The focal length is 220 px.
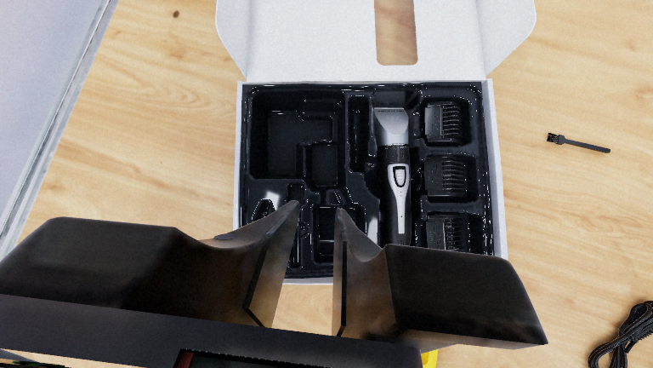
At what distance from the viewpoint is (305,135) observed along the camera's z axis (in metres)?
0.277

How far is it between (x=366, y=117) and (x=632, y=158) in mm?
361

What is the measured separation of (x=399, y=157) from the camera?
0.245 meters

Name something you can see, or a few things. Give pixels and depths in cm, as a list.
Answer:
- small black cleaning brush (560, 140): 29.0 cm
- black coiled charging cord (638, 320): 26.0 cm
- guide comb (451, 114): 25.1 cm

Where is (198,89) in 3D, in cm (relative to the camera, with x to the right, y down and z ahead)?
(-17.5, -12.9, 30.4)

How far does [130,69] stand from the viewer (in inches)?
12.09

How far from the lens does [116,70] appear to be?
0.307 m

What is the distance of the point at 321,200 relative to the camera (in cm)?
23.9

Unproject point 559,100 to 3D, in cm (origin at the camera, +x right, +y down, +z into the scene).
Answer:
(31.4, -11.2, 30.0)

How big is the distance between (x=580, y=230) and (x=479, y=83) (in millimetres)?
236

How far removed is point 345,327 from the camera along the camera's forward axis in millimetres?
78

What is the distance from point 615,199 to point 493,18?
28.3cm

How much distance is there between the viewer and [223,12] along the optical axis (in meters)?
0.201

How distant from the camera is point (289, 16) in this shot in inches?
9.95

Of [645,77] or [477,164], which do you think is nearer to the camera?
[477,164]

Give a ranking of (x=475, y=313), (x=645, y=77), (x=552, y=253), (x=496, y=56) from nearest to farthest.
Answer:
(x=475, y=313)
(x=496, y=56)
(x=552, y=253)
(x=645, y=77)

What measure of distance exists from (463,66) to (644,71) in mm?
293

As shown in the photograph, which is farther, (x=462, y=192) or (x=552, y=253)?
(x=552, y=253)
